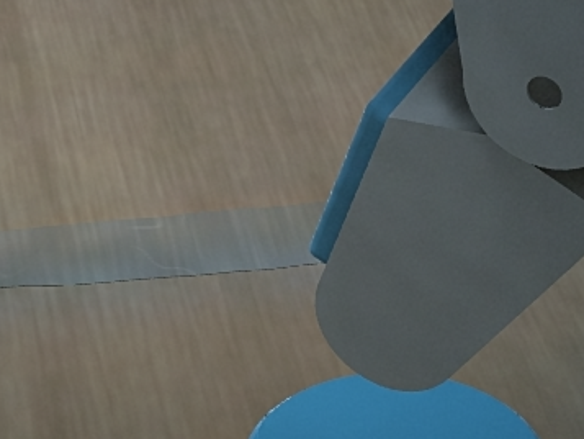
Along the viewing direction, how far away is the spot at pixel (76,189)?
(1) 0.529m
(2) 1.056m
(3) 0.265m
1

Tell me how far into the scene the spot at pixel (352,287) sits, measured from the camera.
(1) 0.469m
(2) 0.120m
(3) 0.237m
3

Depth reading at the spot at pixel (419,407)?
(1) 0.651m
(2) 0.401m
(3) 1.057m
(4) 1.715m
2

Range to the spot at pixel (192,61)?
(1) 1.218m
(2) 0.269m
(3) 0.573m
3

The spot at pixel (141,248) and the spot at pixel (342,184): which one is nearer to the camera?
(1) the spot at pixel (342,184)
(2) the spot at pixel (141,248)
1

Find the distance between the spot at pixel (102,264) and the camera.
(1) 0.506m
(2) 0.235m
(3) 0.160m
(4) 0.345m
1

